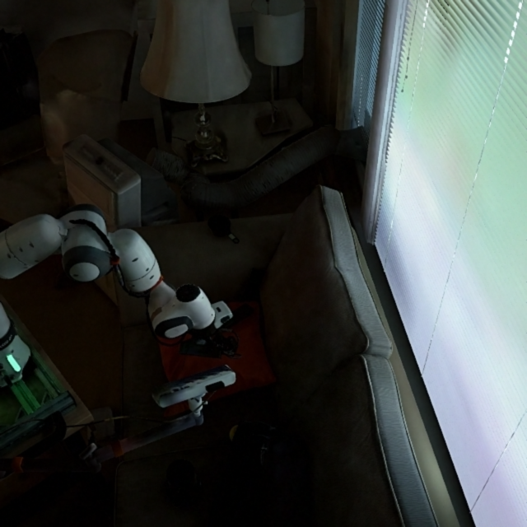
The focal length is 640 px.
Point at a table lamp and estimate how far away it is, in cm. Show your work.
Position in the image: (183, 41)
Endpoints: (141, 83), (250, 83)
Size in pixels = 250 - 141 = 109 px
Real size: about 44.4 cm
Distance from the camera = focal length * real size / size in pixels = 640 * 44.4 / 109 = 260.7 cm
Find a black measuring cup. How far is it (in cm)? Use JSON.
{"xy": [216, 221], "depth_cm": 243.2}
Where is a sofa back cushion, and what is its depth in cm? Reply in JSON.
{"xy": [383, 482], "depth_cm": 152.7}
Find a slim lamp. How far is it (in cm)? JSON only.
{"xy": [282, 38], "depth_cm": 269.5}
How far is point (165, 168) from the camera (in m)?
2.909
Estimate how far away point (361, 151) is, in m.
2.890
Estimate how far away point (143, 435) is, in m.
1.345
